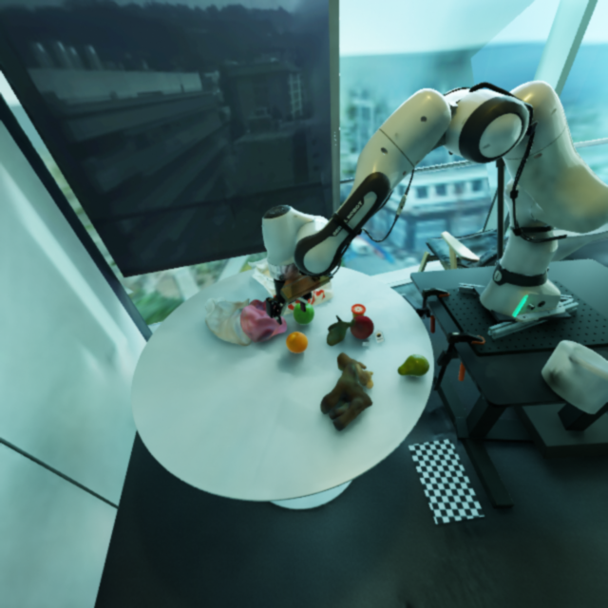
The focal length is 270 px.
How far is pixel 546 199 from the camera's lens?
0.617 m

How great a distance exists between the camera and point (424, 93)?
50.1cm

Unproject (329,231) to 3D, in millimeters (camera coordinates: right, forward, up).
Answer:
(53, 576, 153)

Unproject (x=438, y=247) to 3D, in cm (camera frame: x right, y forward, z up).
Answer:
(103.0, 209.9, 43.3)

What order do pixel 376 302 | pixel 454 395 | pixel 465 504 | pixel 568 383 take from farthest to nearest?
1. pixel 454 395
2. pixel 465 504
3. pixel 376 302
4. pixel 568 383

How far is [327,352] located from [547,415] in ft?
4.058

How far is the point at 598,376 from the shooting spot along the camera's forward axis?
0.581 metres

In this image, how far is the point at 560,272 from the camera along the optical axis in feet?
3.514

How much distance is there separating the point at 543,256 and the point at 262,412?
0.861 metres

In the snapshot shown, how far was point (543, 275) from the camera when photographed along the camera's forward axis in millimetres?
761

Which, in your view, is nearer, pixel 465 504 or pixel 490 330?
pixel 490 330

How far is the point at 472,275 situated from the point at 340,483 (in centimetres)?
91.6

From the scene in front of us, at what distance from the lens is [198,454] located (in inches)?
27.02

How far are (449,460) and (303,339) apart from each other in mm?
1035

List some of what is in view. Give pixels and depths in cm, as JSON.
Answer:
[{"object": "chequered board", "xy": [447, 480], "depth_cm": 124.9}, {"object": "cloth", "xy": [226, 326], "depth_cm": 96.8}, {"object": "red radish", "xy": [361, 326], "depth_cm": 90.4}, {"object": "white rounded block", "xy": [585, 385], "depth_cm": 60.8}, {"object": "green pear", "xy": [418, 369], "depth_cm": 76.3}, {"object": "orange fruit", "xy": [297, 341], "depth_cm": 87.5}]

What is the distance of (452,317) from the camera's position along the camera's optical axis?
90.9cm

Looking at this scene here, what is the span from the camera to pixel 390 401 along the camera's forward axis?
2.466ft
